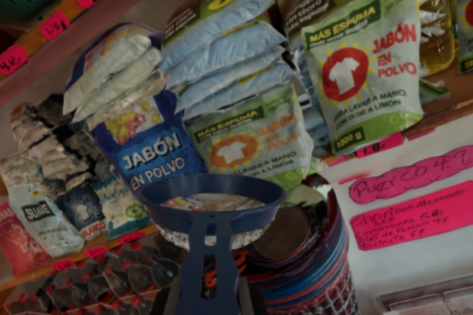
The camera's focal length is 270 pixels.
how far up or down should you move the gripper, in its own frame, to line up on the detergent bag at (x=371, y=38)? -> up 18.2 centimetres
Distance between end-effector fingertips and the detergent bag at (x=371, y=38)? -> 36.6 centimetres
